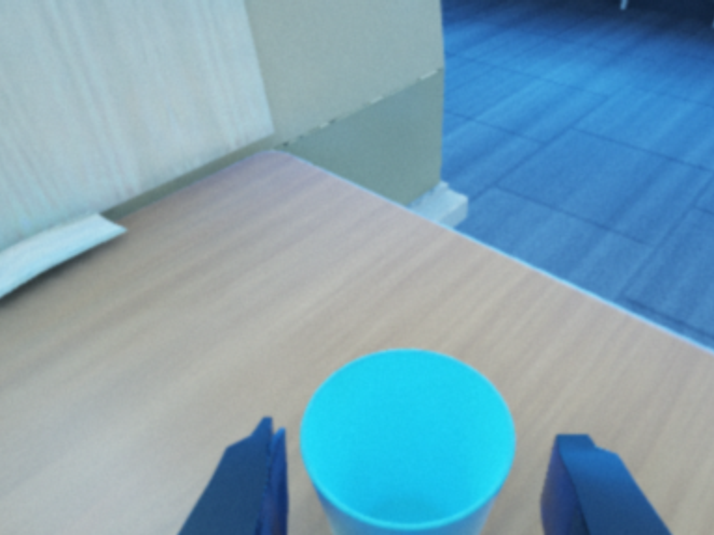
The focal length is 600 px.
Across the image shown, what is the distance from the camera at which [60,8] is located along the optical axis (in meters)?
0.24

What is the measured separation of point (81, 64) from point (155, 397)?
0.15 metres

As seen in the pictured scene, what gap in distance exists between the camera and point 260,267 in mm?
251

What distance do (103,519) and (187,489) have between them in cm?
2.2

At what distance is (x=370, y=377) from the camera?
0.14m

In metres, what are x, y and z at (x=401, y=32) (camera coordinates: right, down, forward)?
(0.030, -0.155, 0.394)

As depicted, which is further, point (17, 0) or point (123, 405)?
point (17, 0)

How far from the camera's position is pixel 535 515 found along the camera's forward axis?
16.1 cm

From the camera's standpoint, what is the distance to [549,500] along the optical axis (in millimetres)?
116

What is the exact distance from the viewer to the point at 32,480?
0.18 metres

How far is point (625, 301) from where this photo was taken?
1346 millimetres

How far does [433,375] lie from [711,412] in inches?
4.21

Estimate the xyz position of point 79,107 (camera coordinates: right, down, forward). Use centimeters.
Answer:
(-11.6, -6.7, 26.0)

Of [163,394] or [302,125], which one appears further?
[302,125]

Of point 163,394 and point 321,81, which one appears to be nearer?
point 163,394

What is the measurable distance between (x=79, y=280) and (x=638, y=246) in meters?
1.51

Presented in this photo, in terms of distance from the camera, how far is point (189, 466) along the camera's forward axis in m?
0.18

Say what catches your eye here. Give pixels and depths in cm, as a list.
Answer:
- blue plastic cup [403,463]: 15.7 cm
